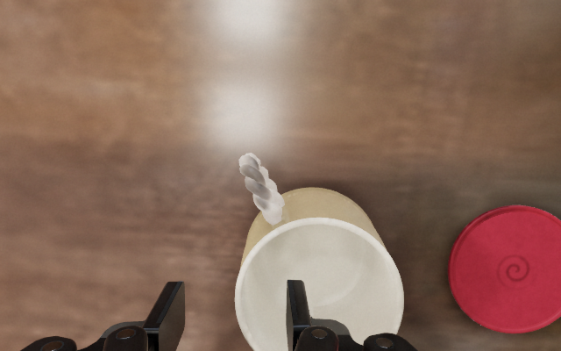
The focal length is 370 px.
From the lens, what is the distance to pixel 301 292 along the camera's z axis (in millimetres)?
142

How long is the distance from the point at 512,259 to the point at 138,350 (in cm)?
24.5

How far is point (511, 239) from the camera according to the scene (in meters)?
0.248

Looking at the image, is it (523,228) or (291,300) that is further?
(523,228)

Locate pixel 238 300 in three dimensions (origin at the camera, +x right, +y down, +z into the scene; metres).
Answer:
(-0.020, 0.059, 0.173)

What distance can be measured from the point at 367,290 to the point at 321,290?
3.3 cm

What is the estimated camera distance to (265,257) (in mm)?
253

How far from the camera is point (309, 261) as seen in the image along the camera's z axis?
9.95 inches

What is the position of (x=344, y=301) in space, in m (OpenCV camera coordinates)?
(0.044, 0.085, 0.248)

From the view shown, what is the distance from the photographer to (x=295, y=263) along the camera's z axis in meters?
0.253

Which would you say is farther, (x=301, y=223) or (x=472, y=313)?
(x=472, y=313)

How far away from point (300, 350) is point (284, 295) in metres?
0.153

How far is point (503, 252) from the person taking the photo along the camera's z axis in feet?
0.816

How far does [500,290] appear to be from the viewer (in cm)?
25.1

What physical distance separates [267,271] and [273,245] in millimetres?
19

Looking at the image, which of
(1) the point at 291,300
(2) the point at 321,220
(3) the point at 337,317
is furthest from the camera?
(3) the point at 337,317

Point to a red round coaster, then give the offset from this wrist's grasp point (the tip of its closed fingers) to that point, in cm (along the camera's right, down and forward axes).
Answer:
(498, 253), offset (16.7, -0.1, 9.0)

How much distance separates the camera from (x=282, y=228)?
0.169 meters
